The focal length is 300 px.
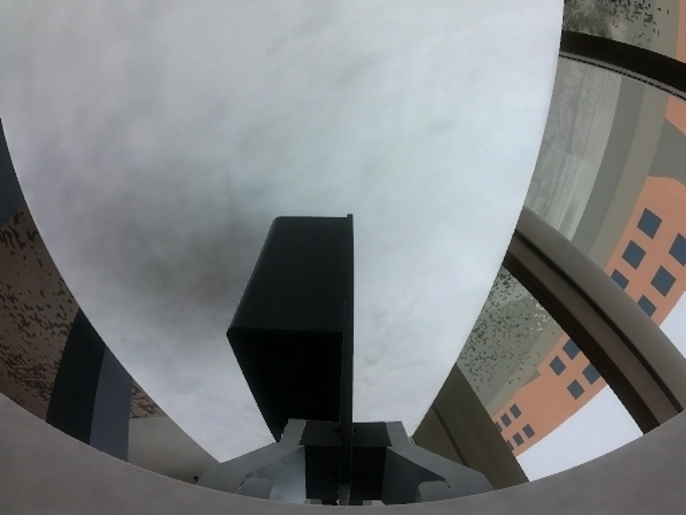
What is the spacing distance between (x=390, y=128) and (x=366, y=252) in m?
0.094

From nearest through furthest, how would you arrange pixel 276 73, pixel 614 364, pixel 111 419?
pixel 276 73, pixel 111 419, pixel 614 364

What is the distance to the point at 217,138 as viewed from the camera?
0.479 ft

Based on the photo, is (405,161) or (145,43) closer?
(145,43)

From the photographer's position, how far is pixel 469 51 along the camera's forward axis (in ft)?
0.505

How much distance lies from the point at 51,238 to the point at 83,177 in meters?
0.055

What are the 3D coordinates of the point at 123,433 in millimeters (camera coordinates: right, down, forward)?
(-481, 387, 463)

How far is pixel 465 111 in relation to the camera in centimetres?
18.1

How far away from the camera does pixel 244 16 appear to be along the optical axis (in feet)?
0.366

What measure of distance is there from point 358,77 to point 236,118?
2.79 inches

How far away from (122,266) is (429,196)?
0.224 m

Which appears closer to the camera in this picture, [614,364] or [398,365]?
[398,365]

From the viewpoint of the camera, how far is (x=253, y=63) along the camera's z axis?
5.06 inches

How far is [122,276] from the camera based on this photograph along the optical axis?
0.562 feet

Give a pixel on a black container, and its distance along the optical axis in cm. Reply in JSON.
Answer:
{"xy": [300, 290], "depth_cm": 10.1}

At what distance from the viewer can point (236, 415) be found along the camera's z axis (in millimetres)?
318

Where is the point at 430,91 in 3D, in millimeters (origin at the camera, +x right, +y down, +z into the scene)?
(55, -104, 166)

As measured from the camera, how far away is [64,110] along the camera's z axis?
0.101m
